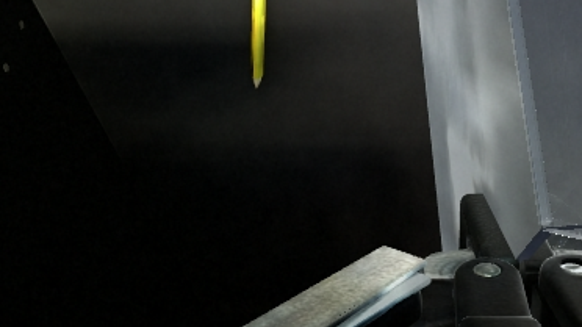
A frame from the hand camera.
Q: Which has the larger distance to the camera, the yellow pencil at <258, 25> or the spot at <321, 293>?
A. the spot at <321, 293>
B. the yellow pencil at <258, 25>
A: B
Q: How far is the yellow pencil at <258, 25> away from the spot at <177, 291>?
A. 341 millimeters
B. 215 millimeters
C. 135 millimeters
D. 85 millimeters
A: A
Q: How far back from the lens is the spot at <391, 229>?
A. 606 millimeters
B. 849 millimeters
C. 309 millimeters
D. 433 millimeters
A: A
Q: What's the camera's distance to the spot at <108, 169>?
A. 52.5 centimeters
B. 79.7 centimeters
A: A
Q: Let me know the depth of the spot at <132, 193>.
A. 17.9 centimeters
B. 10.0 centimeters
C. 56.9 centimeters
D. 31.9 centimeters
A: C
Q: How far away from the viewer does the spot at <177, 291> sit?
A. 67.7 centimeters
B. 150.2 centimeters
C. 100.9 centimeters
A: A
